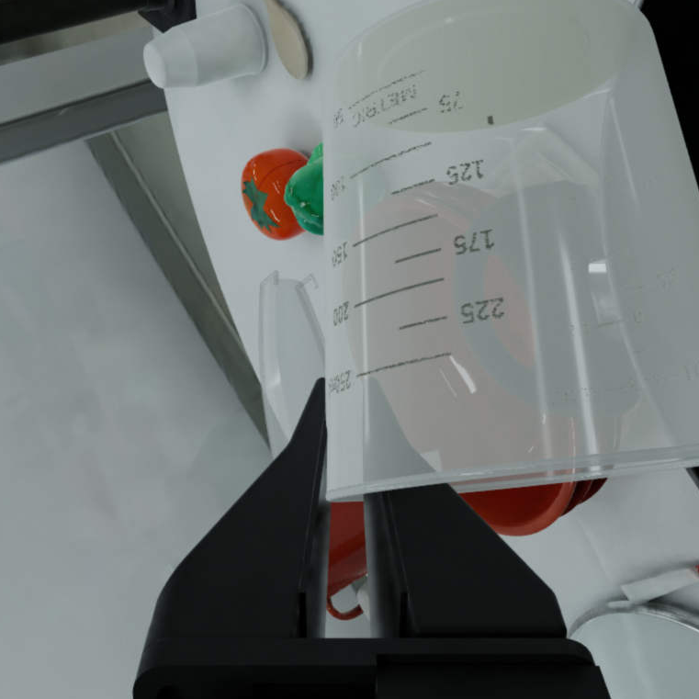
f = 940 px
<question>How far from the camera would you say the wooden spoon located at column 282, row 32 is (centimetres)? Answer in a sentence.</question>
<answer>Relative to the camera, the wooden spoon located at column 282, row 32 sits at a depth of 56.8 centimetres.</answer>
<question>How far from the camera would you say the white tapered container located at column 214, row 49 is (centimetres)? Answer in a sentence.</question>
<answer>Relative to the camera, the white tapered container located at column 214, row 49 sits at a depth of 57.5 centimetres.</answer>
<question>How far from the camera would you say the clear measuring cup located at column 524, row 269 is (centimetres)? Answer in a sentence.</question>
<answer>Relative to the camera, the clear measuring cup located at column 524, row 269 sits at a depth of 14.8 centimetres.</answer>
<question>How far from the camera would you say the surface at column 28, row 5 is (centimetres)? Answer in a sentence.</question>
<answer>Relative to the camera, the surface at column 28, row 5 sits at a depth of 60.8 centimetres.</answer>
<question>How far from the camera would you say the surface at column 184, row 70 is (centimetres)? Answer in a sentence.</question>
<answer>Relative to the camera, the surface at column 184, row 70 sits at a depth of 57.2 centimetres.</answer>
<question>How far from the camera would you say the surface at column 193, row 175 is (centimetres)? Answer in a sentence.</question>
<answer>Relative to the camera, the surface at column 193, row 175 sits at a depth of 77.2 centimetres.</answer>
